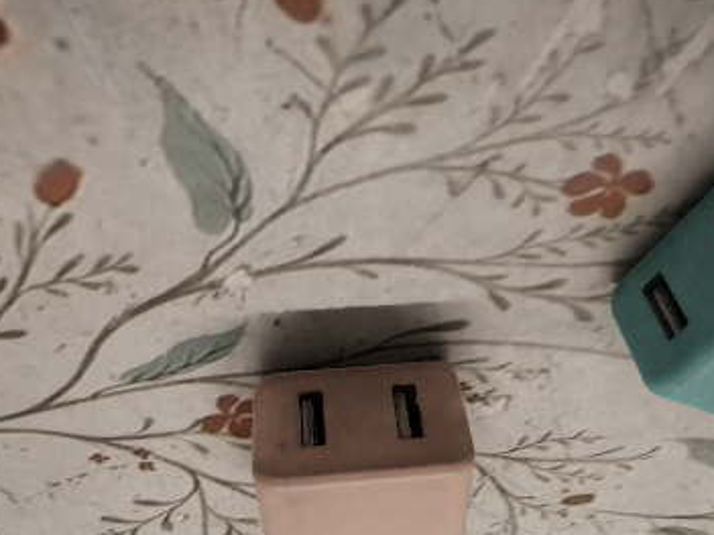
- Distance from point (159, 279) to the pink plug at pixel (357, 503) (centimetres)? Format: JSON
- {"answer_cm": 5.4}
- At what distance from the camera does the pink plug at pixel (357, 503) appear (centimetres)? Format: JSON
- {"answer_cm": 14.1}
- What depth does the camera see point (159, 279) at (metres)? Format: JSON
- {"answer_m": 0.138}
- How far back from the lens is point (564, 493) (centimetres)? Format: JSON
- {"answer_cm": 19.8}
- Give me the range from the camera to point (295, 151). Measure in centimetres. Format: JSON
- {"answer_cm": 12.2}
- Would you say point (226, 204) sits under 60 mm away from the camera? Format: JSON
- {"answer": false}
